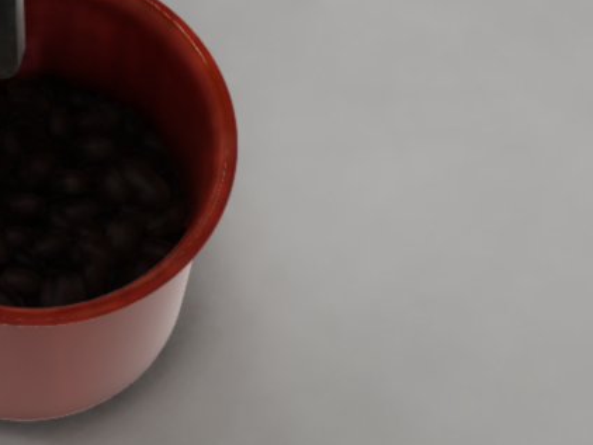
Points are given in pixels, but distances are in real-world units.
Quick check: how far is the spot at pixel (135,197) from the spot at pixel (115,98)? About 29 mm apart.
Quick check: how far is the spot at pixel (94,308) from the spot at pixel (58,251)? About 55 mm apart.
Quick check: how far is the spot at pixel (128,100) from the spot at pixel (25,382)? About 76 mm apart.
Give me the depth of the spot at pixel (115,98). That's 642 mm.
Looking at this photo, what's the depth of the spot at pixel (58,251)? About 621 mm from the camera.
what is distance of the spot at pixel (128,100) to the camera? Maybe 639 mm.
